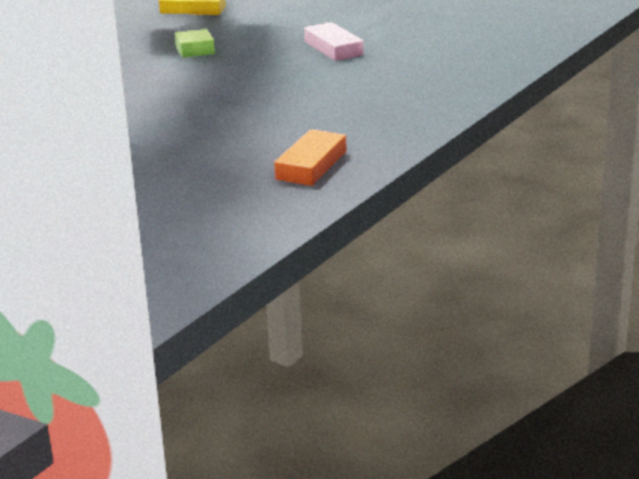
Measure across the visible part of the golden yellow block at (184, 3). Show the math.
Actual span ≈ 6.7 cm
Edge pixels: (158, 3), (226, 3)
Apparent span = 226 - 158 = 68 px
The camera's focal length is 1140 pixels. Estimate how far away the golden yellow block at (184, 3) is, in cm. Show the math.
Distance from the camera = focal length · actual span / apparent span = 1140 · 6.7 / 68 = 112.3 cm
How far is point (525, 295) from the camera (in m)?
2.062
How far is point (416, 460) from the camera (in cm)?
165.5
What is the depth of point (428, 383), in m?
1.821
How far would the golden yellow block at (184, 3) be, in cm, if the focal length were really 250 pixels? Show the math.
Distance from the camera = focal length · actual span / apparent span = 250 · 6.7 / 68 = 24.6 cm
